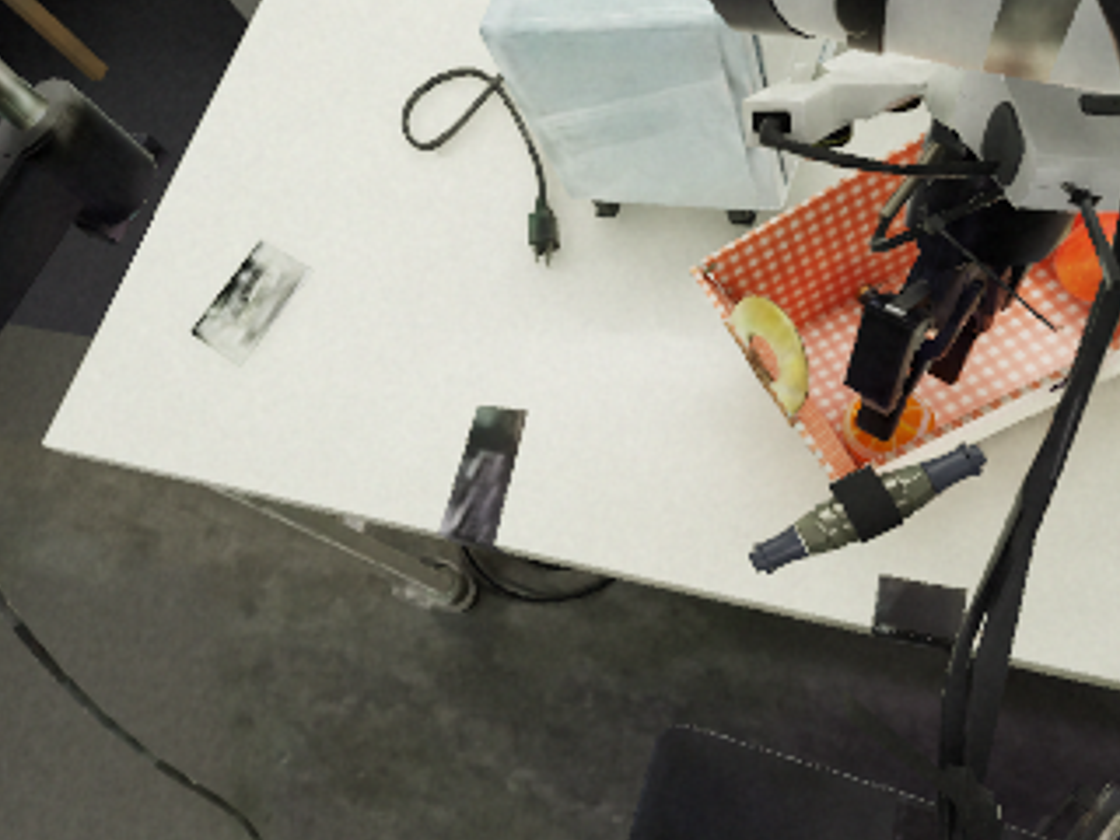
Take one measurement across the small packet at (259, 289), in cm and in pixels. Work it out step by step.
Physical span ≈ 12.0 cm
Edge pixels: (214, 349), (286, 255)
Apparent span = sqrt((286 - 214)^2 + (349 - 255)^2) = 118 px
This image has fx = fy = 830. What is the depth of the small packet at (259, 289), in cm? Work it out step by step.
Depth = focal length * physical span / apparent span = 830 * 12.0 / 118 = 84.4 cm
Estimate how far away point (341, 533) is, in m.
1.170
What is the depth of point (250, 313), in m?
0.830
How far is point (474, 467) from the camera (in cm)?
66.8
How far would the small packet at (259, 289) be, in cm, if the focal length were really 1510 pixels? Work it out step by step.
Depth = focal length * physical span / apparent span = 1510 * 12.0 / 118 = 153.6 cm
